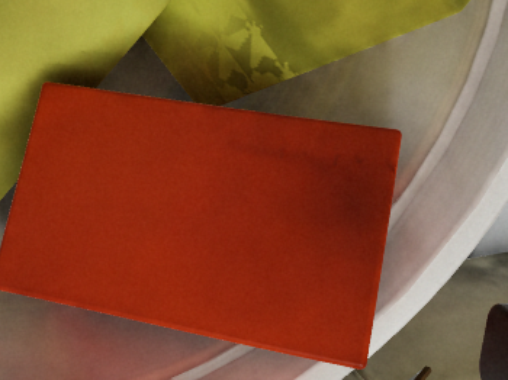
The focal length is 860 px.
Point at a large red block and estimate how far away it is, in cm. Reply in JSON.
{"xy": [230, 215], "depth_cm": 13.0}
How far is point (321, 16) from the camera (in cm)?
12.5
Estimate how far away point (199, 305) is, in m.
0.13
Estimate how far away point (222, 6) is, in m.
0.14
